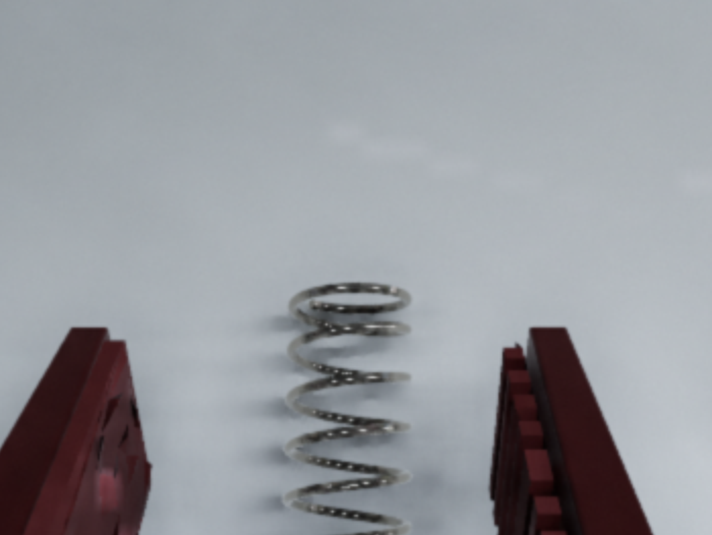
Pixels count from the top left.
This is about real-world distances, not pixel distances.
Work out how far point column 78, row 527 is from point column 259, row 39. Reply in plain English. The distance is about 82 millimetres.
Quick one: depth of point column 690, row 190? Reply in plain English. 132 millimetres, roughly.
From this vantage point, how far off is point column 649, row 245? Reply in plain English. Point column 649, row 245 sits about 130 millimetres away.
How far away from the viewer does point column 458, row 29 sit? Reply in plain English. Roughly 139 millimetres.
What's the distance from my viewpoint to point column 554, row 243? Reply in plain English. 130 millimetres from the camera.
